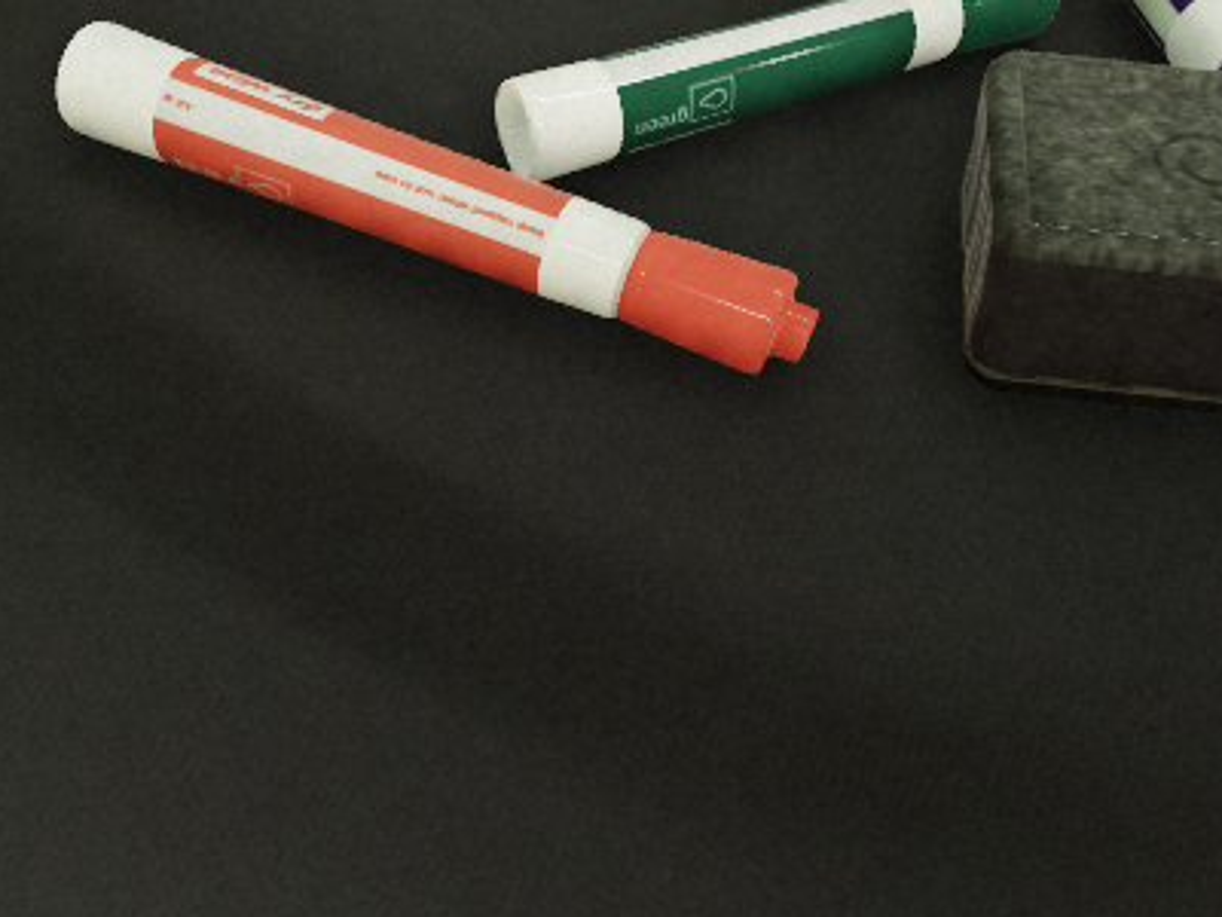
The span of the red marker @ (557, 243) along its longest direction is 9.2 centimetres.
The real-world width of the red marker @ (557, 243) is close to 1.6 centimetres.
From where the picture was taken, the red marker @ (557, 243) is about 19.0 centimetres away.
